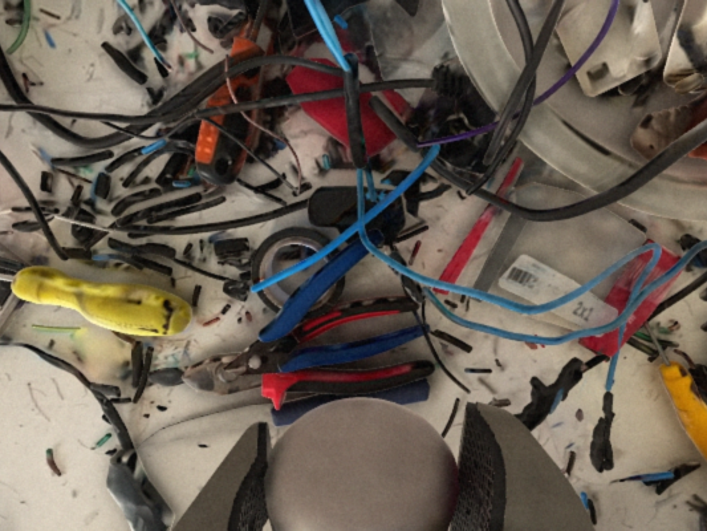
pixel (x=243, y=283) to the yellow screwdriver @ (x=167, y=309) straight line:
4.4 cm
pixel (x=460, y=503) or the blue handled snips @ (x=281, y=344) nearer camera:
Pixel (x=460, y=503)
the yellow screwdriver @ (x=167, y=309) depth (from camera):
22.0 cm
pixel (x=126, y=151) distance to camera:
23.3 cm
Euclidean distance pixel (x=588, y=363) to the blue handled snips @ (x=281, y=344):
19.7 cm
direct distance pixel (x=126, y=151)–pixel (x=460, y=503):
25.4 cm
distance from camera to pixel (x=364, y=321):
23.7 cm
pixel (x=243, y=283) camera distance:
23.4 cm
